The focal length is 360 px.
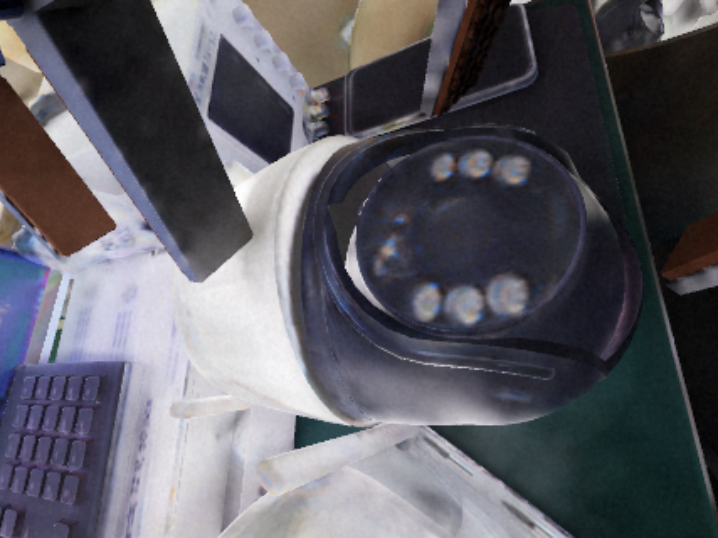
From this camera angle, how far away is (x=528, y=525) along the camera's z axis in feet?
0.644

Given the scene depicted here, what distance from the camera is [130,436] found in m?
0.233

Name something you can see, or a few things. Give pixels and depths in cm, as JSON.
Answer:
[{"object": "black keyboard", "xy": [66, 416], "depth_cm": 24.4}]

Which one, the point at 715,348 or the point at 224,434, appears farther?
the point at 715,348

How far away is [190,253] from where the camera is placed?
0.088m

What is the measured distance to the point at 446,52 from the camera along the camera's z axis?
0.298ft

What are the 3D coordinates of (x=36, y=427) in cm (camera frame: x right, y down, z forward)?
(-22.2, 11.0, 25.5)

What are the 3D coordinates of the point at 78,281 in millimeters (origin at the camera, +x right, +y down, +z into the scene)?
(-251, 11, 330)

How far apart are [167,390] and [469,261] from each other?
224 mm

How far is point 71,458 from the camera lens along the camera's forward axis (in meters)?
0.231

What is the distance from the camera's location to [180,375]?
9.24 inches

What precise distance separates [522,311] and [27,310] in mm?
391

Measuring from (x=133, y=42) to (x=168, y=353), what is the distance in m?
0.221

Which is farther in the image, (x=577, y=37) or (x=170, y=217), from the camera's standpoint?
(x=577, y=37)

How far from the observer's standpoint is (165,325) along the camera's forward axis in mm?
257

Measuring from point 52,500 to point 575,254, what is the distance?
31.7cm

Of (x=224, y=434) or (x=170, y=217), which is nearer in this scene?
(x=170, y=217)

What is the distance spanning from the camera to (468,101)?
0.941 feet
